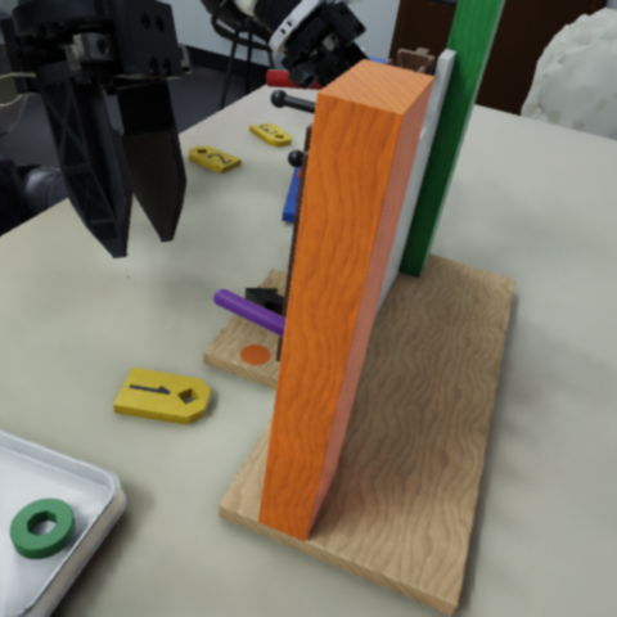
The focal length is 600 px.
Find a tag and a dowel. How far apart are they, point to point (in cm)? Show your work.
Tag: pixel (163, 395), depth ~ 39.5 cm
Dowel: pixel (237, 301), depth ~ 27.5 cm
Offset across the image ~ 8.9 cm
Depth offset = 39.5 - 27.5 = 12.0 cm
Total distance = sqrt(offset across the image**2 + depth offset**2) = sqrt(8.9**2 + 12.0**2) = 14.9 cm
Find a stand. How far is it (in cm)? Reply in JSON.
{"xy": [395, 435], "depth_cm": 38.8}
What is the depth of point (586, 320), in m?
0.551
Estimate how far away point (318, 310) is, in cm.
23.2
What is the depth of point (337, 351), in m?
0.240
